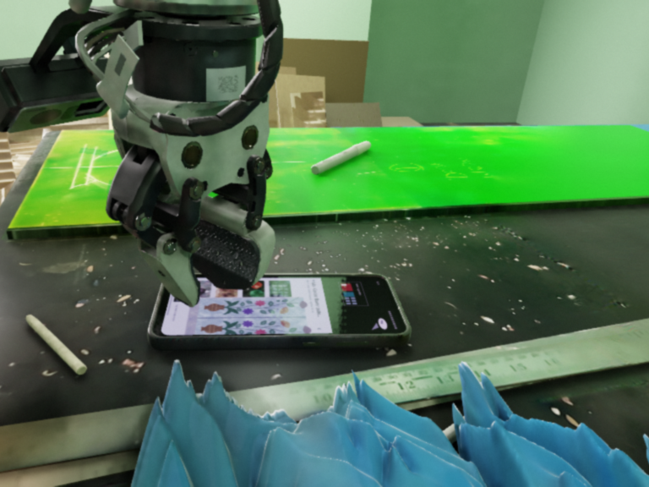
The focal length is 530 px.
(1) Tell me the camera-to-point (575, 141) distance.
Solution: 31.7 inches.
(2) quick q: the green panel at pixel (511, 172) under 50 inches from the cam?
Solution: Yes.
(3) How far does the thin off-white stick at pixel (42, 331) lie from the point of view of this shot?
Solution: 12.6 inches.
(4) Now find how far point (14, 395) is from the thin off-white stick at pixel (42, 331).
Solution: 1.9 inches.
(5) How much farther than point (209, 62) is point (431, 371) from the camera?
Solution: 3.7 inches.
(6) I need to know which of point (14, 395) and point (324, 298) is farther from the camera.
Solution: Point (324, 298).
